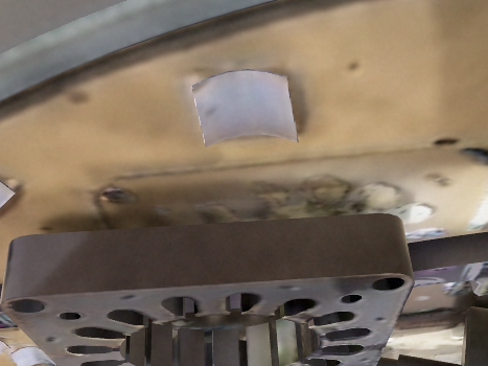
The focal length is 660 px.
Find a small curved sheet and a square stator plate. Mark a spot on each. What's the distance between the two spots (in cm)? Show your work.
Small curved sheet: pixel (216, 108), depth ≈ 10.2 cm
Square stator plate: pixel (274, 262), depth ≈ 11.7 cm
Gap in the image plane ≈ 2.8 cm
Depth gap = 11.7 - 10.2 = 1.5 cm
Straight-line distance = √(gap in the image plane² + depth gap²) = √(2.8² + 1.5²) = 3.2 cm
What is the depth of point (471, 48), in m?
0.096
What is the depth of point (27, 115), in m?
0.103
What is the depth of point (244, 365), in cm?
17.6
